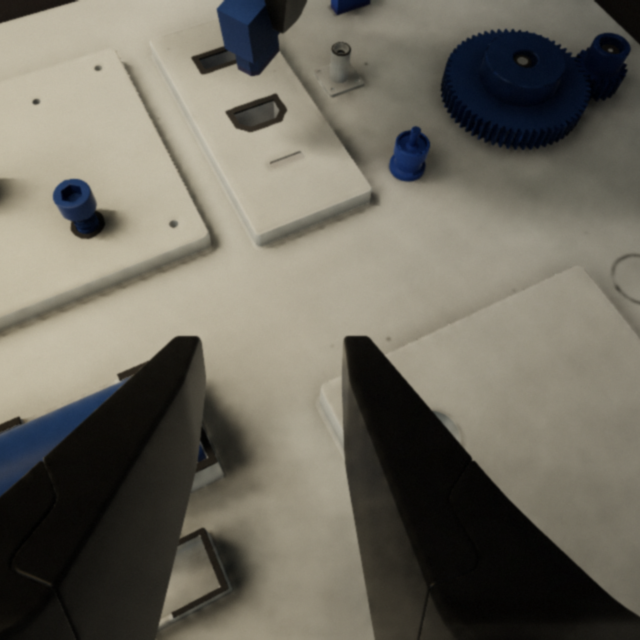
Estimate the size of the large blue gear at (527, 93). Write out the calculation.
True size ≈ 6.1 cm
Edge pixels: (446, 66), (583, 112)
Size in the image = √((583 - 446)² + (112 - 66)²) = 145 px
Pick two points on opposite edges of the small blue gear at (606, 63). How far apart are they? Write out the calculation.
True size ≈ 2.5 cm
Edge pixels: (596, 36), (616, 90)
Size in the image = √((616 - 596)² + (90 - 36)²) = 58 px
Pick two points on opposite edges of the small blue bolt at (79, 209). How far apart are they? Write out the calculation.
True size ≈ 2.2 cm
Edge pixels: (64, 180), (91, 232)
Size in the image = √((91 - 64)² + (232 - 180)²) = 59 px
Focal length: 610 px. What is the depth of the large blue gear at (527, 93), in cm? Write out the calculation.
Distance = focal length × true size / size in the image = 610 × 6.1 / 145 = 25.7 cm
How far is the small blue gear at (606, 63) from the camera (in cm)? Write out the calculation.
Distance = focal length × true size / size in the image = 610 × 2.5 / 58 = 26.3 cm
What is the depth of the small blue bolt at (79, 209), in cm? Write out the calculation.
Distance = focal length × true size / size in the image = 610 × 2.2 / 59 = 22.7 cm
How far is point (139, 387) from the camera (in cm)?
8.4
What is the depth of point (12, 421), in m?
0.181
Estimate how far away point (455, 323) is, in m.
0.206
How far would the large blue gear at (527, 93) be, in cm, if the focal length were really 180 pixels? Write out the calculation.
Distance = focal length × true size / size in the image = 180 × 6.1 / 145 = 7.6 cm
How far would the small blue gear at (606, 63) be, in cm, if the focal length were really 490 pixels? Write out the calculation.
Distance = focal length × true size / size in the image = 490 × 2.5 / 58 = 21.1 cm
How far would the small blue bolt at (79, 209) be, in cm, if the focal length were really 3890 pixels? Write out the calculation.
Distance = focal length × true size / size in the image = 3890 × 2.2 / 59 = 145.1 cm
